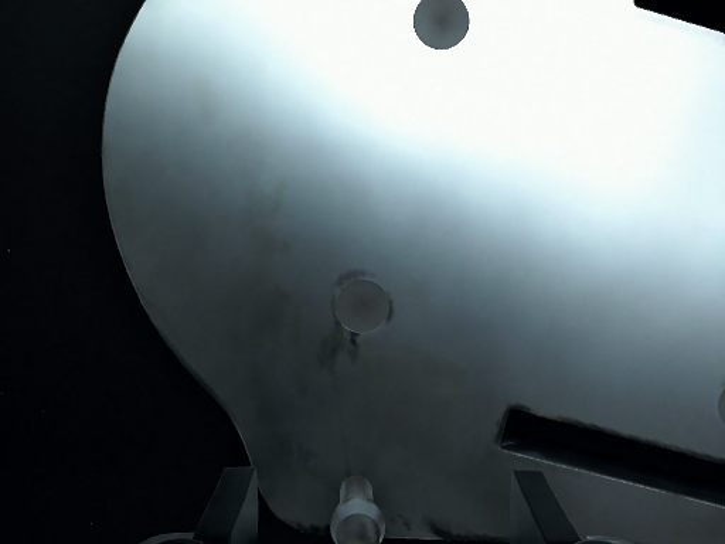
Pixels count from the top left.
- depth reading for the spot at 446,135: 178 mm
- the spot at 275,320 distance to camera: 182 mm
- the spot at 183,463 depth (from camera): 208 mm
